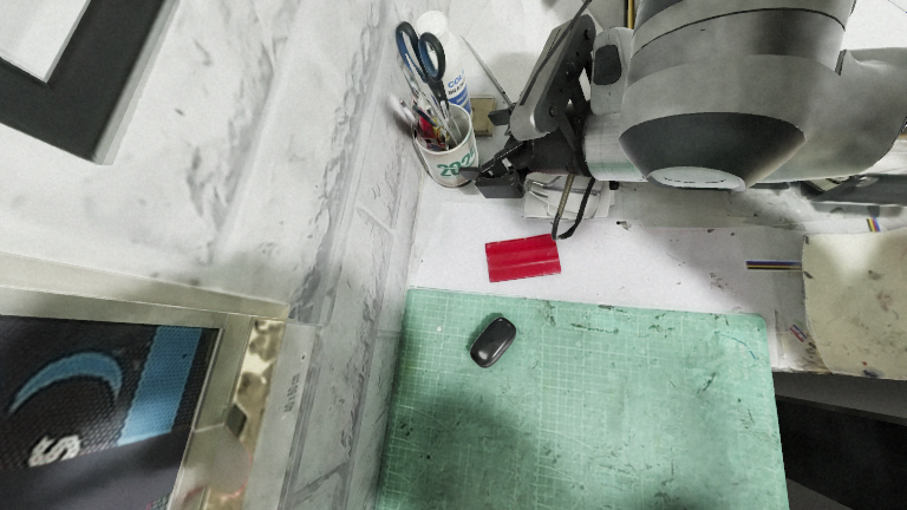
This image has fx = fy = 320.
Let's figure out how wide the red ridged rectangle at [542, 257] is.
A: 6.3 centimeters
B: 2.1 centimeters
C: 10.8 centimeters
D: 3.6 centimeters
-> A
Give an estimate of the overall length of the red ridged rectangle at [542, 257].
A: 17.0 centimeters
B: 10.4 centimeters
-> B
